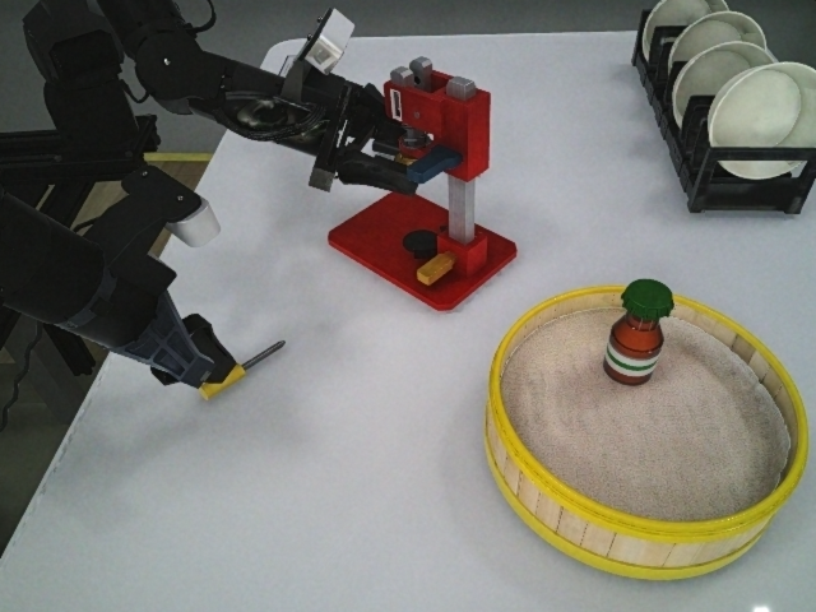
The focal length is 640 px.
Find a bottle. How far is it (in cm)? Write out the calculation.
Pixel: (638, 362)
Edge pixels: (608, 342), (657, 358)
Apparent span = sqrt((657 - 608)^2 + (358 - 342)^2) = 52 px
True span: about 3.6 cm
Depth = focal length * true span / apparent span = 640 * 3.6 / 52 = 44.3 cm
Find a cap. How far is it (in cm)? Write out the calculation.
Pixel: (635, 298)
Edge pixels: (623, 300), (672, 300)
Apparent span = 672 - 623 = 49 px
True span: about 3.2 cm
Depth = focal length * true span / apparent span = 640 * 3.2 / 49 = 41.8 cm
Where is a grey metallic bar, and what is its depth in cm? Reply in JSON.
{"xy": [459, 208], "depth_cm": 58.1}
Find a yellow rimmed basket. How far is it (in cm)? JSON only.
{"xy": [685, 545], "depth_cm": 38.4}
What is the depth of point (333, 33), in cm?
51.3
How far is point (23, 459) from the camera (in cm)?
102.0
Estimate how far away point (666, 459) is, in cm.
44.5
